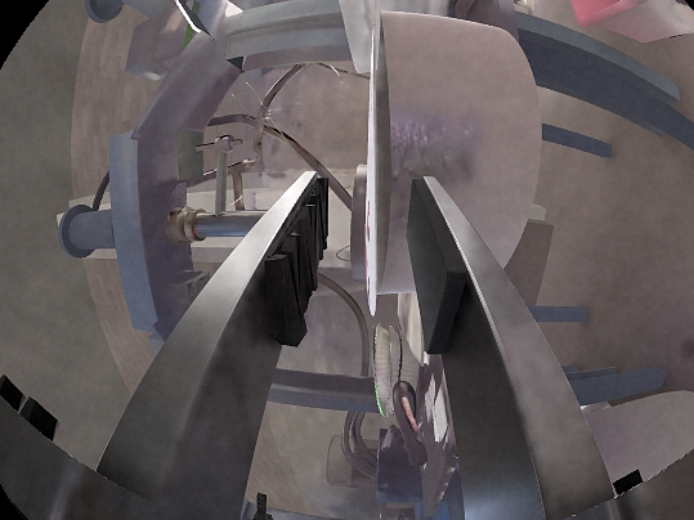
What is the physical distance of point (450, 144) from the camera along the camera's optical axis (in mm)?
111

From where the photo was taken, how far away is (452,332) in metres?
0.04

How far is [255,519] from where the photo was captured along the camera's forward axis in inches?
17.70

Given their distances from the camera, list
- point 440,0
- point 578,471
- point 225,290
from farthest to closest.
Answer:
point 440,0
point 225,290
point 578,471

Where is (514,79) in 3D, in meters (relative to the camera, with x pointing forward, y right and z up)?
(0.104, 0.078, 0.089)

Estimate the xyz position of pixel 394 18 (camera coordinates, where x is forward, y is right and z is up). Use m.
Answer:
(0.115, 0.022, 0.128)

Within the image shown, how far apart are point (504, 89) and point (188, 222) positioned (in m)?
0.54

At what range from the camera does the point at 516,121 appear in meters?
0.11

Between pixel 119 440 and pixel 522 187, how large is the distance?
15.4cm

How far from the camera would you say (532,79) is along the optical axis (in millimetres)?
105

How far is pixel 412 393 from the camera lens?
0.37 m

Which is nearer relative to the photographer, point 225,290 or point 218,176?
point 225,290

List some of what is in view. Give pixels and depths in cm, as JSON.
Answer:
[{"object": "hose", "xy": [259, 116], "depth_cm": 57.8}, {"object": "press ram", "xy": [222, 222], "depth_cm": 49.6}]

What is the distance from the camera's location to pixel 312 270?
6.4 cm

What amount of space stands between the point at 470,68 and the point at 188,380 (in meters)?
0.14

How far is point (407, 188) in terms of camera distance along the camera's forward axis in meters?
0.12

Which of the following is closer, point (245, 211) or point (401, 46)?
point (401, 46)

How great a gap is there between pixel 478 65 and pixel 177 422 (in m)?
0.15
